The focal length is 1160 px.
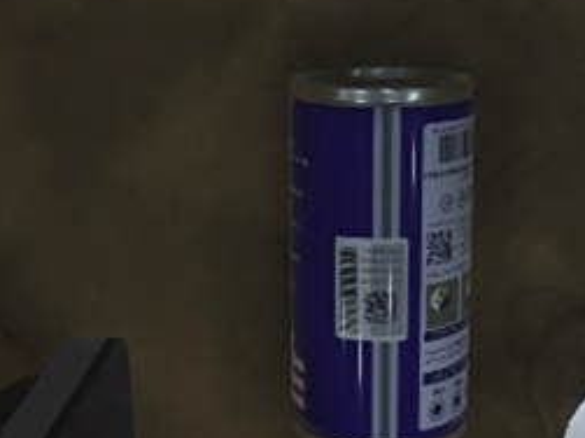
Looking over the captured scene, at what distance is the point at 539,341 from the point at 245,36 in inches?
4.53

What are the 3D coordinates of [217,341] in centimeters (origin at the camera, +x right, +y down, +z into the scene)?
(-2.0, 3.4, 32.2)

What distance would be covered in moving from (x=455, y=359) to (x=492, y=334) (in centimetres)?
3.9

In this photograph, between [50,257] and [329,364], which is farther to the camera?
[50,257]

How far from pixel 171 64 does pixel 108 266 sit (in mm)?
58

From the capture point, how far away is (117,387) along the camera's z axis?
0.148 m

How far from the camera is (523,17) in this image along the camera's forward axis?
0.972 ft

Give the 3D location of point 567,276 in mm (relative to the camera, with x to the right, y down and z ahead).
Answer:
(75, 16, 312)

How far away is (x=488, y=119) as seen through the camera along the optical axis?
0.995 feet

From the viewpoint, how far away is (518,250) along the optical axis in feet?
1.022

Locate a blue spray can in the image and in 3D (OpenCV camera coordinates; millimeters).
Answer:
[388,399], at (23, 43, 275)

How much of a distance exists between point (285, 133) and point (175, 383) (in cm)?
7.7

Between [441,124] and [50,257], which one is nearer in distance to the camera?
[441,124]

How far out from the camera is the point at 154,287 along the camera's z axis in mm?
319

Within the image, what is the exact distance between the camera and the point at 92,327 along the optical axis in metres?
0.323

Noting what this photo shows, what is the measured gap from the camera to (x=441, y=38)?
0.299 m

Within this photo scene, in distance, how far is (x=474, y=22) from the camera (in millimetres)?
297
